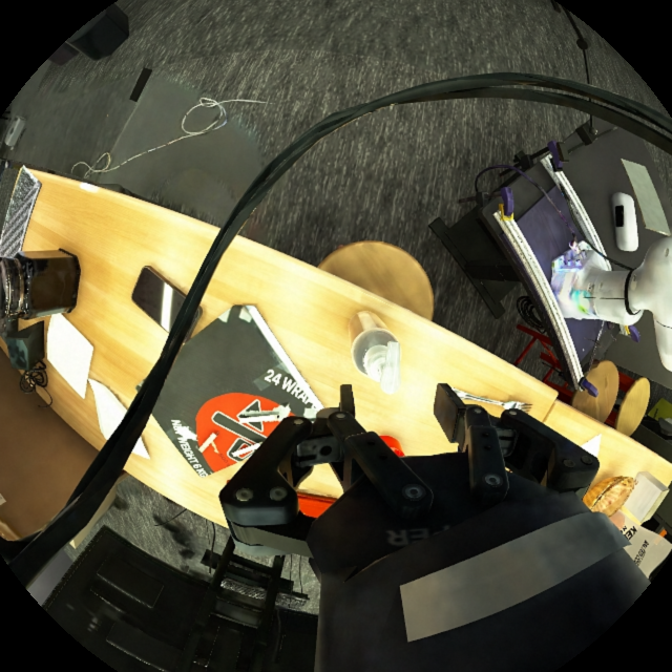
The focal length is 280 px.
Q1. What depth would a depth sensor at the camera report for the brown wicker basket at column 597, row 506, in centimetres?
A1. 44.8

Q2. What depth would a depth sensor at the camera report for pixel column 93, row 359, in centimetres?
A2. 41.3

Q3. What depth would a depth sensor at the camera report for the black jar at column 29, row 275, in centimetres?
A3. 25.1

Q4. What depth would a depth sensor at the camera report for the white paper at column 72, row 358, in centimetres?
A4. 41.2

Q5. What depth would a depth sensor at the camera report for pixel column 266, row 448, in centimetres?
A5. 9.3

